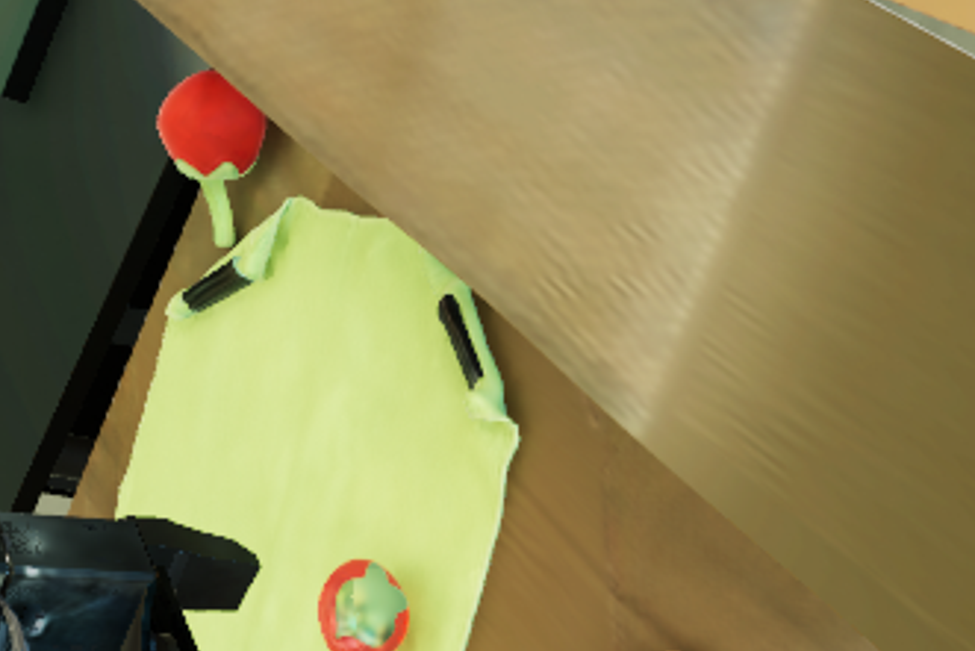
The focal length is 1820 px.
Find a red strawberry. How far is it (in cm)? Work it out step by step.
Location: (360, 596)
Edge pixels: (318, 612), (409, 612)
Span in pixels = 409 - 318 = 91 px
Actual span ≈ 3.7 cm
Depth = focal length · actual span / span in pixels = 1820 · 3.7 / 91 = 74.0 cm
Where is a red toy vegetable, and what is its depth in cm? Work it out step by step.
Location: (225, 122)
Edge pixels: (185, 173), (265, 131)
Span in pixels = √((265 - 185)² + (173 - 131)²) = 90 px
Actual span ≈ 4.4 cm
Depth = focal length · actual span / span in pixels = 1820 · 4.4 / 90 = 89.0 cm
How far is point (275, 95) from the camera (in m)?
0.651
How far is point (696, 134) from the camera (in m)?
0.479
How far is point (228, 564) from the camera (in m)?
0.629
